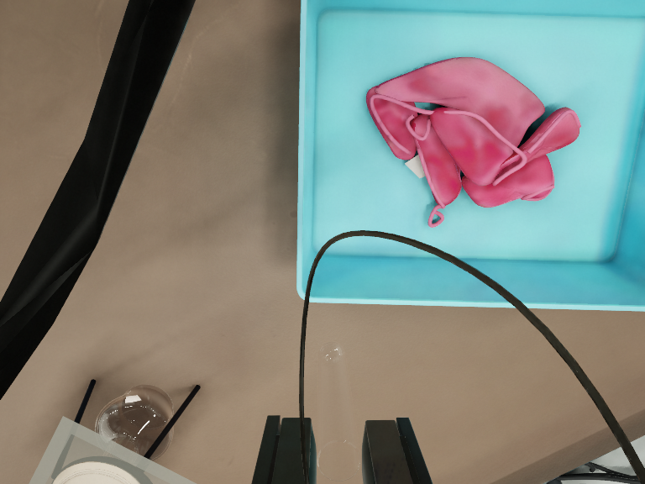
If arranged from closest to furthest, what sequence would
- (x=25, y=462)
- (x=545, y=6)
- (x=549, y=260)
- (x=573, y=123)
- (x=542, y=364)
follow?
(x=545, y=6), (x=573, y=123), (x=549, y=260), (x=542, y=364), (x=25, y=462)

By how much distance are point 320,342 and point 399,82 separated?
26.8 cm

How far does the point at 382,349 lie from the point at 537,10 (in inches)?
13.51

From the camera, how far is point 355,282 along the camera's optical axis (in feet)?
1.408

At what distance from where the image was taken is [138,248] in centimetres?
48.8

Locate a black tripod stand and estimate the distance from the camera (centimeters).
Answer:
(149, 450), 44.4 centimeters

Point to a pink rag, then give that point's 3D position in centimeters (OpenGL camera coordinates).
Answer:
[482, 141], at (13.7, 8.6, -42.5)

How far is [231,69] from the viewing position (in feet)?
1.445

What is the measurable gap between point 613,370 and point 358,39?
431mm

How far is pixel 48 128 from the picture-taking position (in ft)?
1.493

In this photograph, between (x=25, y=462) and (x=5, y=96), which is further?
(x=25, y=462)

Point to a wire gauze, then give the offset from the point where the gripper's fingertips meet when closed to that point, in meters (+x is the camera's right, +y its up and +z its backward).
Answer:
(96,452), offset (-0.193, -0.102, -0.233)

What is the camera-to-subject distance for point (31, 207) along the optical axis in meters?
0.477

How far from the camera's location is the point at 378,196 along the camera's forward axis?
470 millimetres

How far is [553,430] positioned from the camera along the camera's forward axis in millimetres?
546

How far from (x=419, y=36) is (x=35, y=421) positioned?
0.561 meters

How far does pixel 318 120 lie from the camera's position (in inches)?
17.71

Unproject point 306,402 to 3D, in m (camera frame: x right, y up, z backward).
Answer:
(-0.017, -0.174, -0.539)

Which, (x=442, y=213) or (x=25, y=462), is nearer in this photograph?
(x=442, y=213)

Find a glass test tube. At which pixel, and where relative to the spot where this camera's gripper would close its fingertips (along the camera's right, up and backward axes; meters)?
(340,465), offset (0.001, -0.007, 0.002)

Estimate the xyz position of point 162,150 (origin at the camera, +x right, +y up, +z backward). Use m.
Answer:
(-0.149, 0.085, -0.461)
